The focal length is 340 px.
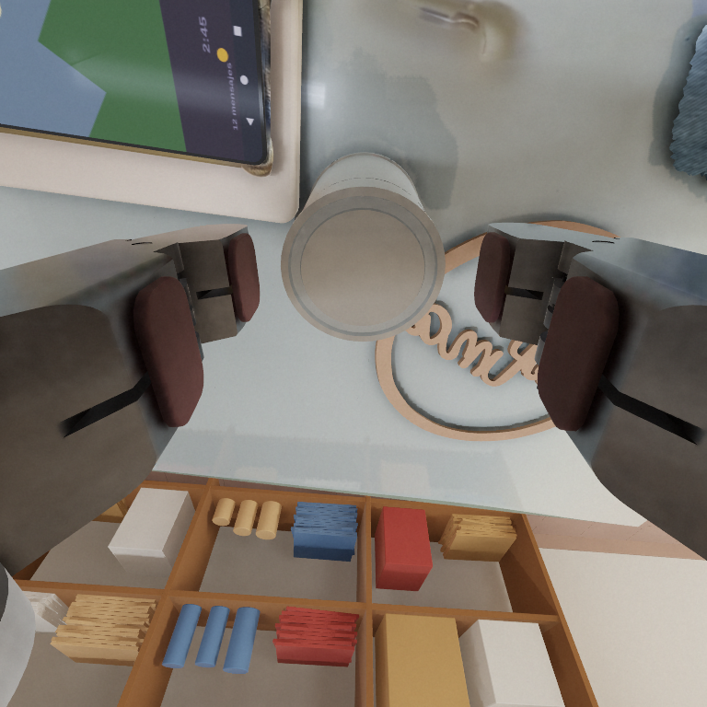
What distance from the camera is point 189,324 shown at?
0.259ft

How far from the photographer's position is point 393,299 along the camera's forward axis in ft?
0.479

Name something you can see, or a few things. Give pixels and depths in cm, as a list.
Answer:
- wooden sign (528, 354): 25.9 cm

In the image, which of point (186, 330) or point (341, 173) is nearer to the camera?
point (186, 330)

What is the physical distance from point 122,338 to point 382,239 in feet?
0.322

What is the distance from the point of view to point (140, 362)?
0.061m

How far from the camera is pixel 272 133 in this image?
0.563 ft

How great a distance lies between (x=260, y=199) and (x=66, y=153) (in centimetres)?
10.0

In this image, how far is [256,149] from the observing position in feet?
0.542

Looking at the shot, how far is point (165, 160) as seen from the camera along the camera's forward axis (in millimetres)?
180

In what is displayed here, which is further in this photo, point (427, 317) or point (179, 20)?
point (427, 317)

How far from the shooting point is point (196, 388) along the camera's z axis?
8.1cm

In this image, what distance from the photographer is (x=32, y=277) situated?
5.9 cm

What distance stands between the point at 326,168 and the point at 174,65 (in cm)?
7.7

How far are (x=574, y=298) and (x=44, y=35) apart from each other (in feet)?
0.729

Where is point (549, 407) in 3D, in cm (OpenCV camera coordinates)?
(4.4, 1.2, 7.6)

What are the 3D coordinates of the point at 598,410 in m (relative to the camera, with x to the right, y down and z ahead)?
(0.044, 0.010, 0.062)
